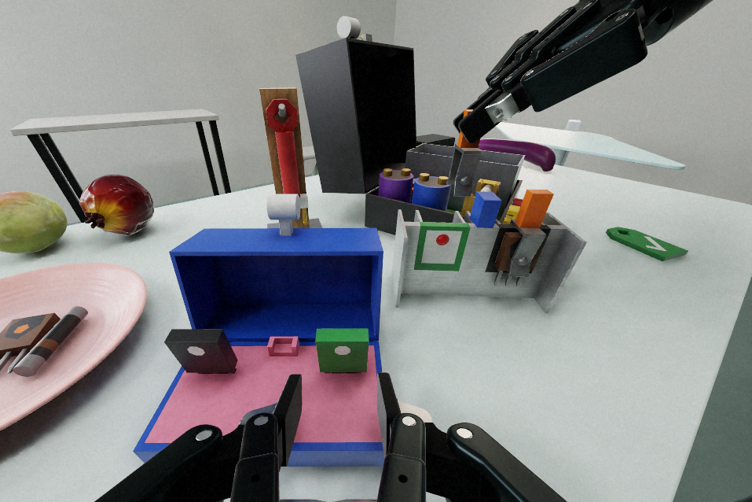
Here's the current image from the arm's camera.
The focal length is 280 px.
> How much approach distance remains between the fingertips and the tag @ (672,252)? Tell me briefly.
18.9 cm forward.
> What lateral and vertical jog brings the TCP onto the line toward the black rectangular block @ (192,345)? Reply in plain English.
Needs 8.3 cm to the left and 2.1 cm up to point at the black rectangular block @ (192,345).
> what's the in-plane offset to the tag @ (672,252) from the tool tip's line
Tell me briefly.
You'd go 39.1 cm to the right and 6.2 cm up.
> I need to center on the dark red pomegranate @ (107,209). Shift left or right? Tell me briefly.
Left for the dark red pomegranate @ (107,209).
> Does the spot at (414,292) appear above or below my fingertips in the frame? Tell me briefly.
The spot at (414,292) appears above the fingertips in the frame.
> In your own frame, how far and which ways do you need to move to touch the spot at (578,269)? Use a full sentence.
Shift 26.5 cm to the right, 4.4 cm up and 17.0 cm forward.
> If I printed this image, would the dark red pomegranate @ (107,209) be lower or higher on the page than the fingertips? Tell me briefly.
In the image, the dark red pomegranate @ (107,209) appears higher than the fingertips.
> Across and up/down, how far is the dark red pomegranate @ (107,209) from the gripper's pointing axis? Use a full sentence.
The gripper should go 28.9 cm to the left and 11.3 cm up.
